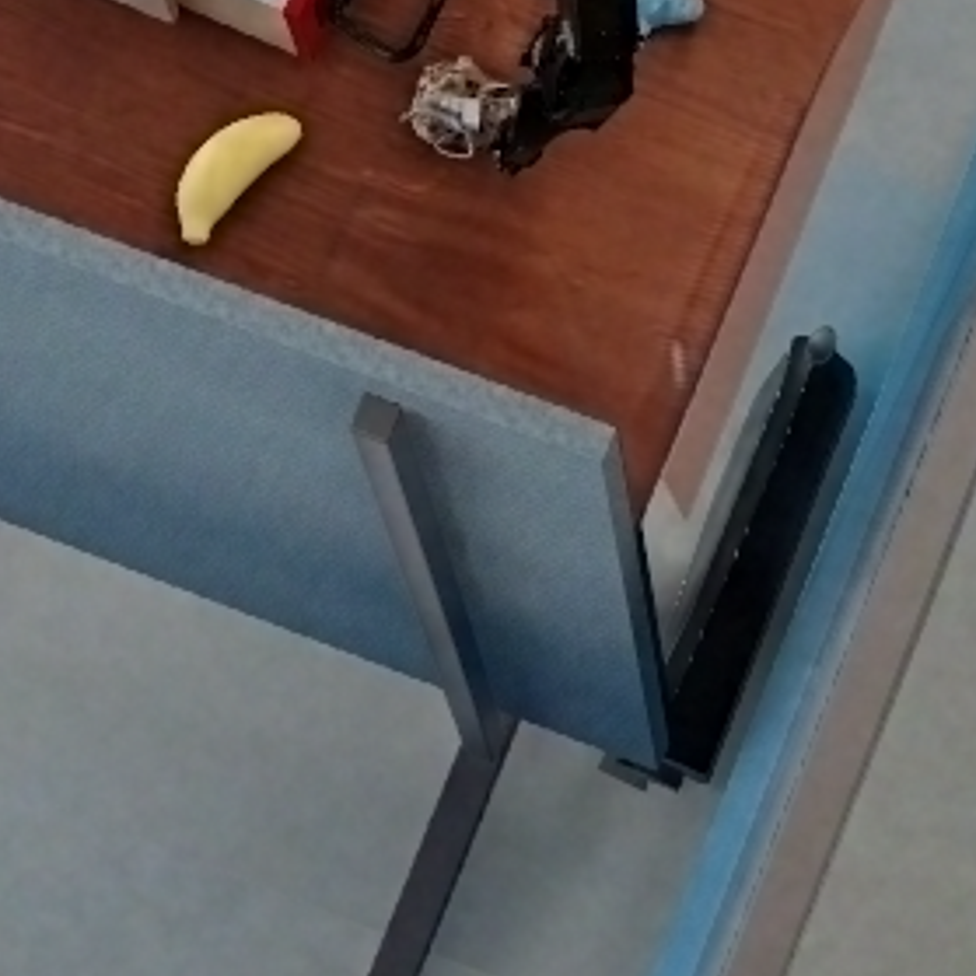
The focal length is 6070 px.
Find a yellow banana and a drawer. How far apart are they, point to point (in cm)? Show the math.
Yellow banana: at (264, 134), depth: about 335.8 cm
Drawer: at (313, 15), depth: about 334.4 cm
Offset in the image plane: about 7.0 cm
Depth offset = 335.8 - 334.4 = 1.4 cm
Straight-line distance = sqrt(offset in the image plane^2 + depth offset^2) = sqrt(7.0^2 + 1.4^2) = 7.1 cm
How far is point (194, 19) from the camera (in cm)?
340.6
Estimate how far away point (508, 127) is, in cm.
328.2
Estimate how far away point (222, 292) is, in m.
3.057
